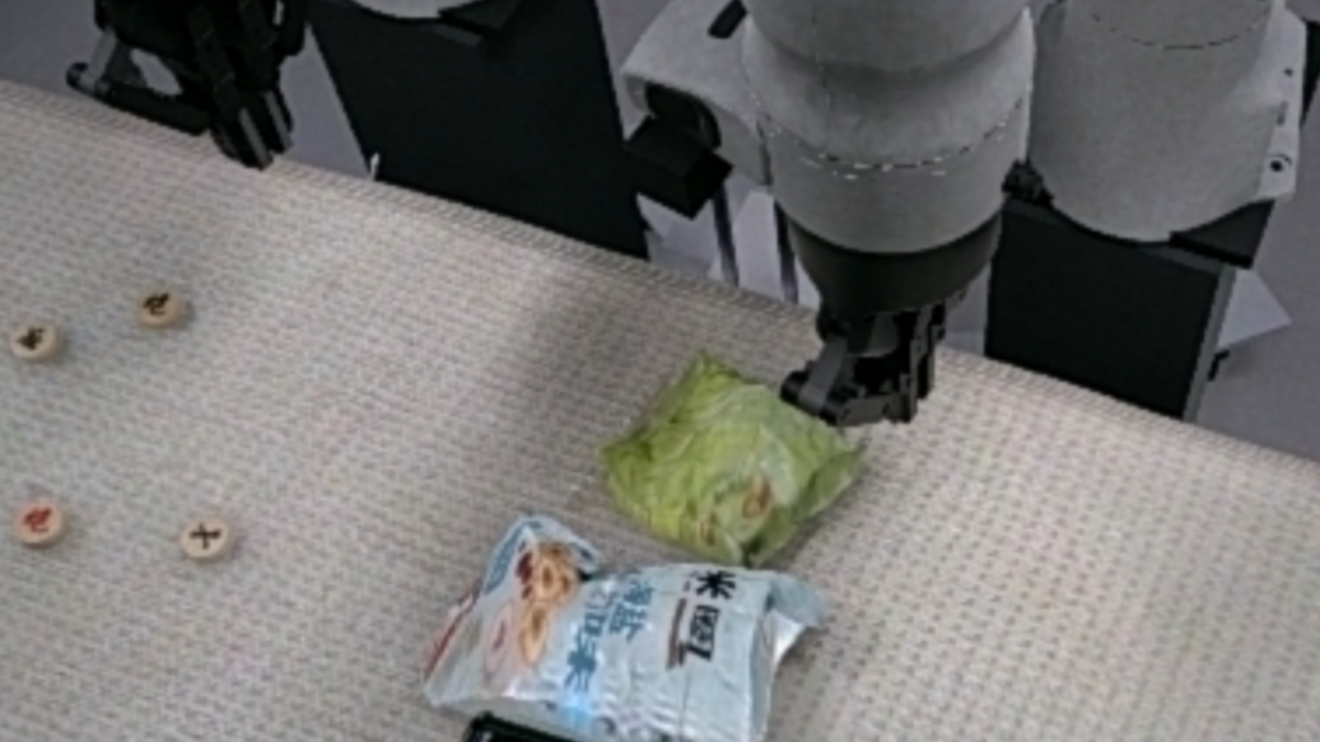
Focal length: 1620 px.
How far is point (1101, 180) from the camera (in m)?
0.93
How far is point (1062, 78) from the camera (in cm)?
91.4
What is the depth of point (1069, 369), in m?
1.07
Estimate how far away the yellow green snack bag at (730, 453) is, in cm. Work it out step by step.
Actual span ≈ 9.3 cm
Opposite edges: (678, 542), (769, 388)
Span in pixels = √((769 − 678)² + (542 − 388)²) = 179 px
Depth = focal length × actual span ÷ span in pixels = 1620 × 9.3 ÷ 179 = 84.2 cm
